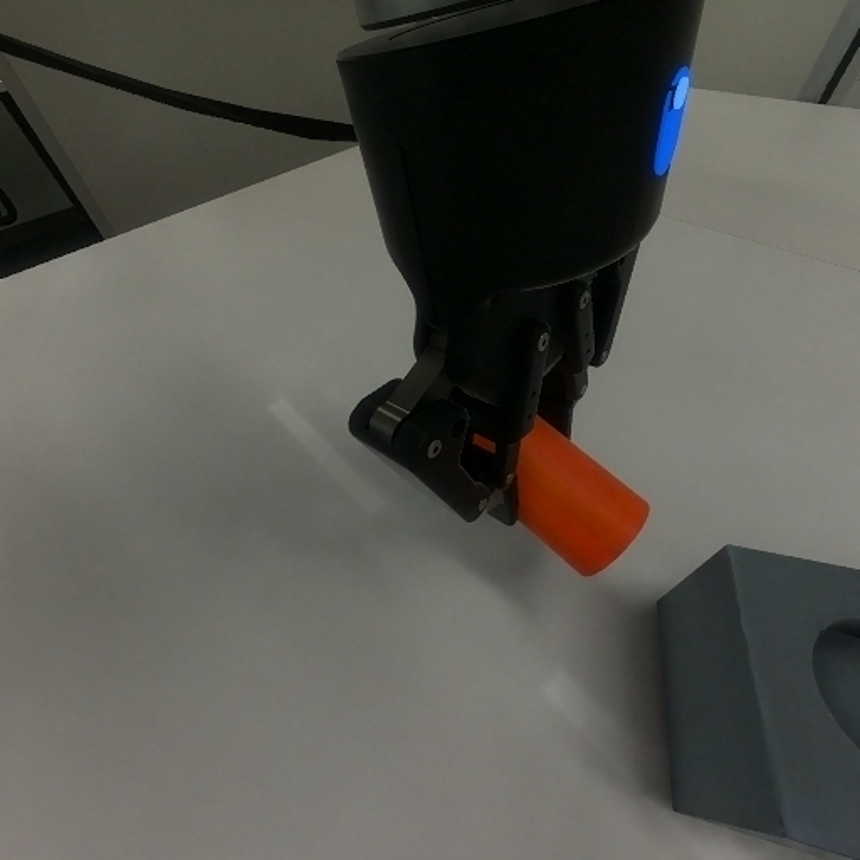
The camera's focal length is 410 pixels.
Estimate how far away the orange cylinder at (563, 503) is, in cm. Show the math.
Real span ≈ 4.4 cm
Endpoints: (537, 537), (597, 461)
Span in the image = √((597 - 537)² + (537 - 461)²) = 97 px
Distance from the camera = focal length × real span / span in the image = 410 × 4.4 / 97 = 18.6 cm
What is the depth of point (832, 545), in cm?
24.5
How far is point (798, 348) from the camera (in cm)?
35.0
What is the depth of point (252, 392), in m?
0.356
